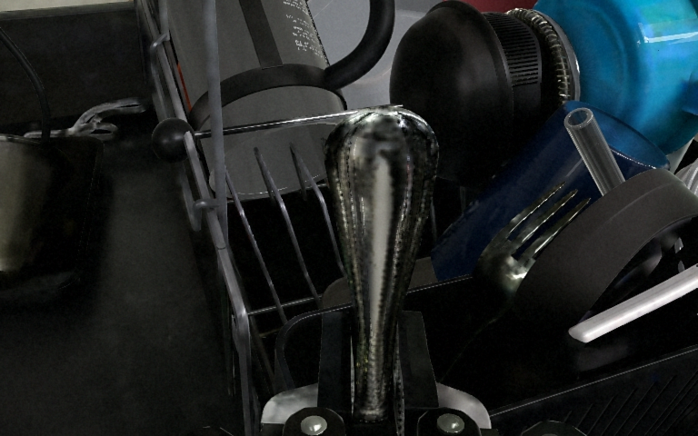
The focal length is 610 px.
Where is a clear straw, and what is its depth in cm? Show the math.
Pixel: (603, 167)
Edges: (581, 156), (606, 143)
Span in the image = √((606 - 581)² + (156 - 143)²) = 28 px
True span ≈ 1.0 cm
Distance = focal length × true span / span in the image = 610 × 1.0 / 28 = 21.8 cm
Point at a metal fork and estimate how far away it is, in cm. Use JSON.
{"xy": [508, 275], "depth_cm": 24.0}
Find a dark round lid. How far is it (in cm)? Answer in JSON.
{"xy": [624, 247], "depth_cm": 20.1}
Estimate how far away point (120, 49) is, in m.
0.58
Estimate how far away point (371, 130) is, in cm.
11.2
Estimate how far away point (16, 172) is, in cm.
41.3
